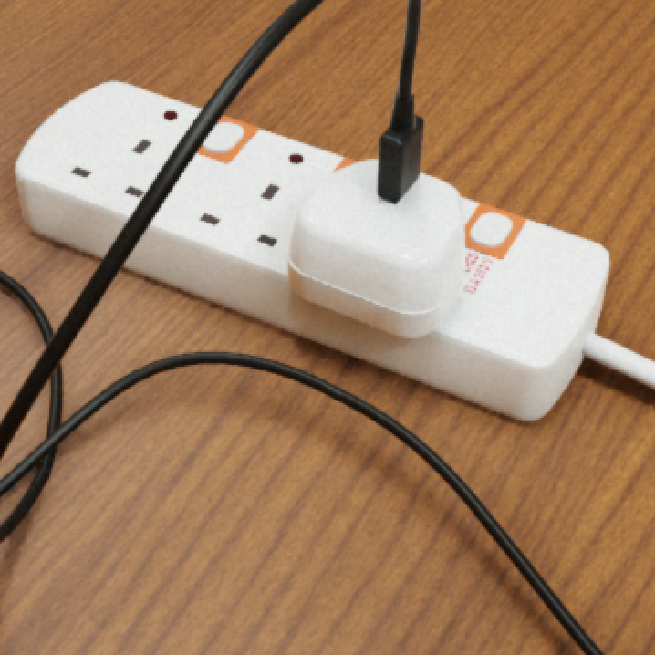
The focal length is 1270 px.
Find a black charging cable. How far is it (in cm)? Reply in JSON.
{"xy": [170, 174], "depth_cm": 24.8}
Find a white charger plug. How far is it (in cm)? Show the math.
Pixel: (420, 238)
Edge pixels: (295, 216), (463, 272)
Span in the image = √((463 - 295)² + (272 - 216)²) = 177 px
True span ≈ 5.5 cm
Distance from the camera = focal length · true span / span in the image = 1270 · 5.5 / 177 = 39.5 cm
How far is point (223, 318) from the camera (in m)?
0.436
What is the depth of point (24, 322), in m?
0.433
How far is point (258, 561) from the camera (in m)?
0.371
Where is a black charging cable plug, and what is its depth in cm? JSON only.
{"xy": [400, 177], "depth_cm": 38.0}
